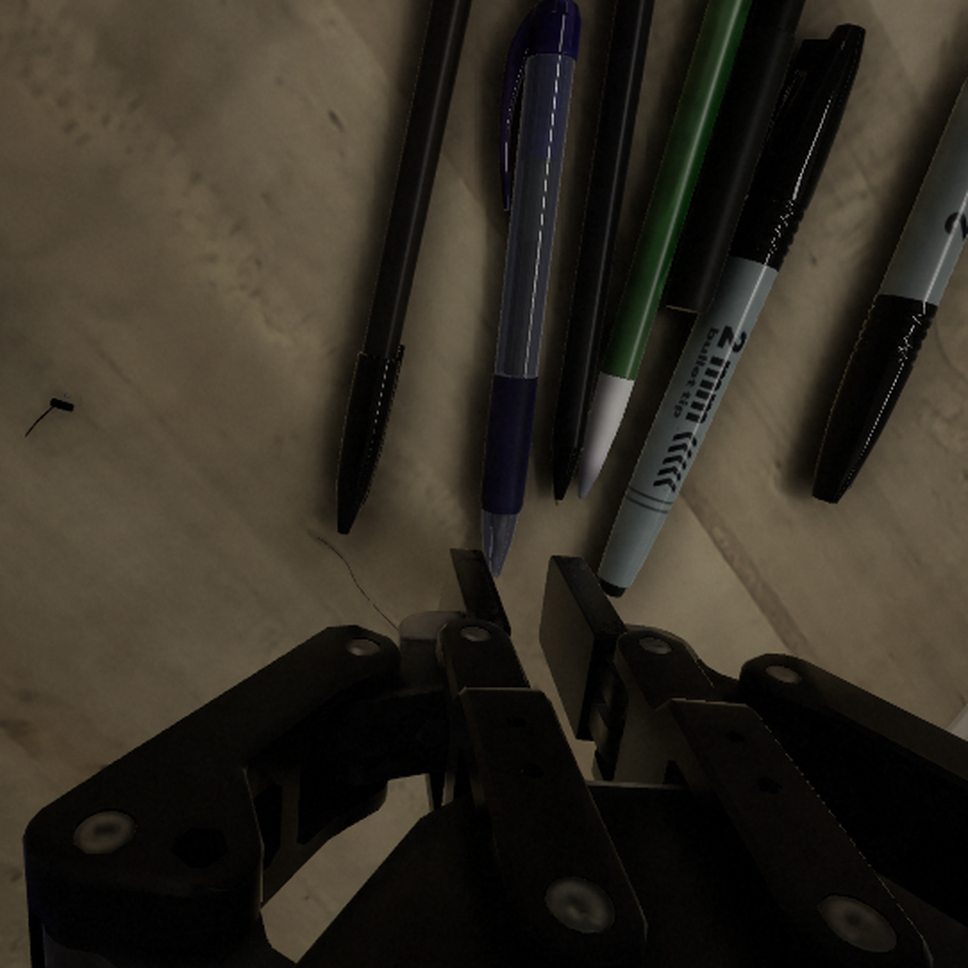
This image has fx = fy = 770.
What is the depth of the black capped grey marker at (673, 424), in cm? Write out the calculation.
True size ≈ 1.2 cm
Opposite edges: (655, 416), (703, 437)
Size in the image = √((703 - 655)² + (437 - 416)²) = 52 px
Distance = focal length × true size / size in the image = 770 × 1.2 / 52 = 17.8 cm
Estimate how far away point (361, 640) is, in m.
0.118
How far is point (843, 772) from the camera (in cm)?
11.6
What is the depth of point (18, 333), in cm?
18.2
